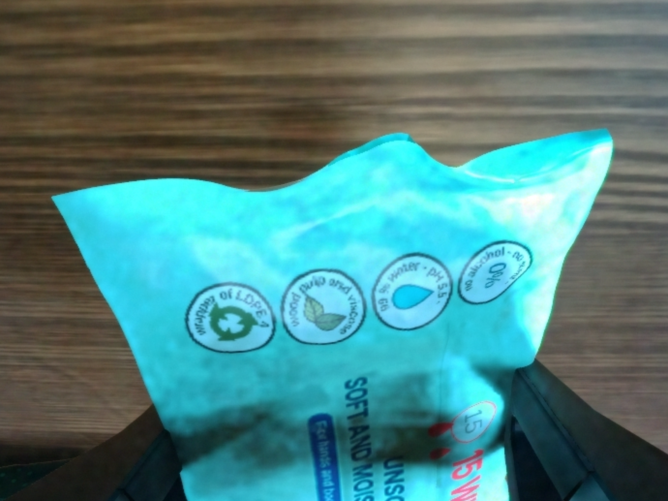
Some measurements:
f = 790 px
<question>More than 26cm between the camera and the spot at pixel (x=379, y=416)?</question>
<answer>No</answer>
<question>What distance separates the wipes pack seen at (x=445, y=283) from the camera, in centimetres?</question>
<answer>The distance between the lens and the wipes pack seen at (x=445, y=283) is 13cm.</answer>
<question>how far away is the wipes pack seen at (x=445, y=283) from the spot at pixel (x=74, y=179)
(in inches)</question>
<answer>The distance of the spot at pixel (x=74, y=179) from the wipes pack seen at (x=445, y=283) is about 5in.</answer>
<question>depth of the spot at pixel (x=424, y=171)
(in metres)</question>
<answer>The distance between the lens and the spot at pixel (x=424, y=171) is 0.12m.</answer>
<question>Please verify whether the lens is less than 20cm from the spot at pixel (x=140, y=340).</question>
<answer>Yes</answer>
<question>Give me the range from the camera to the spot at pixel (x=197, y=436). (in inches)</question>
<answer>Seen from the camera, the spot at pixel (x=197, y=436) lies at a depth of 5in.</answer>
